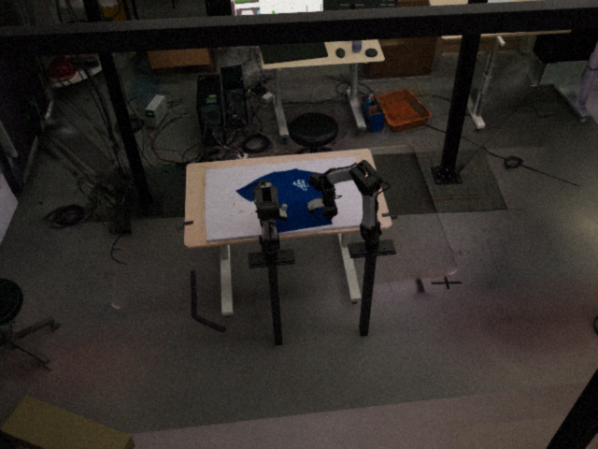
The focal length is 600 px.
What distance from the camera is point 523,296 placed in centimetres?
340.9

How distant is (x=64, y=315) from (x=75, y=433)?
787mm

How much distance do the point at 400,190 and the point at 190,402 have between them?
1.94 meters

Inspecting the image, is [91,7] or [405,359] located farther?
[405,359]

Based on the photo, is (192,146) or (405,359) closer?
(405,359)

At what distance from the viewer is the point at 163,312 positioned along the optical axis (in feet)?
11.11

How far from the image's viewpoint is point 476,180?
4.08 meters

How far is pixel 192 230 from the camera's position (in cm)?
291.5

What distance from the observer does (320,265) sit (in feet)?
11.81

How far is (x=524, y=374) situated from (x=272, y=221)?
1595mm

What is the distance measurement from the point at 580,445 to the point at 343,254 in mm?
1629

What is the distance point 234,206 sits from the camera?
117.98 inches

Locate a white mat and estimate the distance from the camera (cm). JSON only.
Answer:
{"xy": [225, 219], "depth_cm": 293.5}

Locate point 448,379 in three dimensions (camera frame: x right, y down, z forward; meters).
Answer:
(0.755, 0.784, 3.062)

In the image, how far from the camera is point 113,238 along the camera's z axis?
3783mm

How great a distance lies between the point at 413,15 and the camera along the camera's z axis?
101.7 cm

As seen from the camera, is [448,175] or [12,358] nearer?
[12,358]

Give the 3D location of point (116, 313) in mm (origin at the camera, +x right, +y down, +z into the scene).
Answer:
(-1024, 500, 3388)
